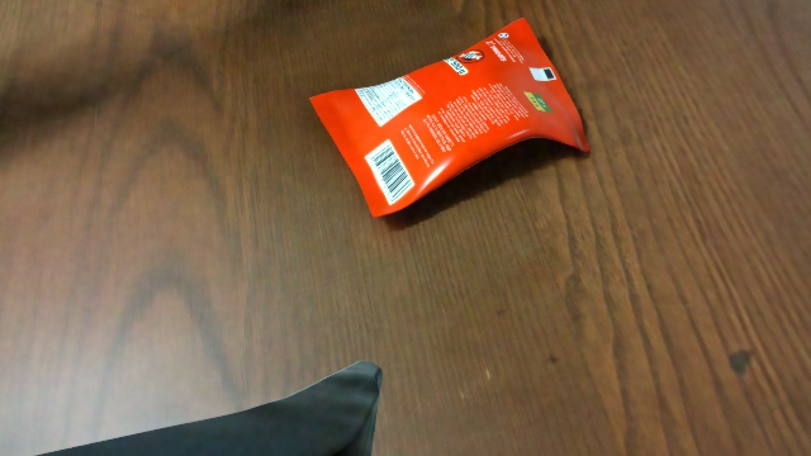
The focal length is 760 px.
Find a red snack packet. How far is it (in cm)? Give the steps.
Position in the image: (517, 103)
Edges: (347, 163), (562, 82)
Size in pixels = √((562 - 347)² + (163 - 82)²) = 230 px
True size ≈ 15.4 cm
Distance from the camera = focal length × true size / size in pixels = 760 × 15.4 / 230 = 50.9 cm
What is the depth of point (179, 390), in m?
0.396
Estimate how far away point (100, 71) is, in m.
0.547
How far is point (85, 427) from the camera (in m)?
0.386
